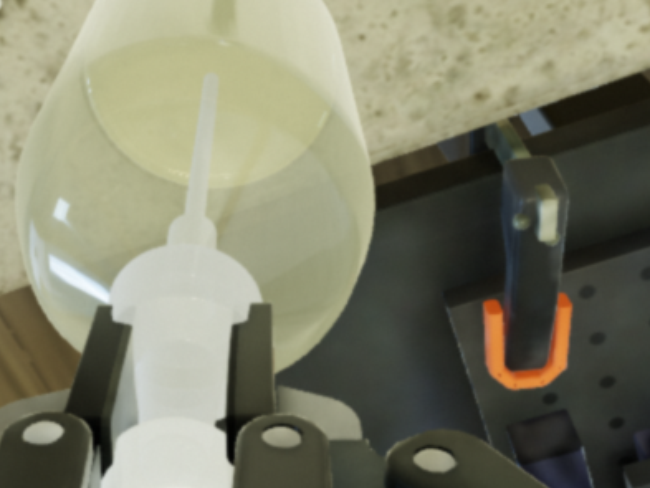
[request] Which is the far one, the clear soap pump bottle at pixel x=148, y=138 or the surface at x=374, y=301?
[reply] The surface at x=374, y=301.
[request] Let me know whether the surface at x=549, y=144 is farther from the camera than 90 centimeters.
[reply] No.
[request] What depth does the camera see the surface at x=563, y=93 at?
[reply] 37.3 centimeters.
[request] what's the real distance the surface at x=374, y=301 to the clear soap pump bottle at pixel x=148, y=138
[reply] 25.4 centimeters.
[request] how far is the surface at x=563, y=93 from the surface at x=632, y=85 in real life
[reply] 36.4 centimeters.
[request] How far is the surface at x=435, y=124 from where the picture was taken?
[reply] 37.5 centimeters.
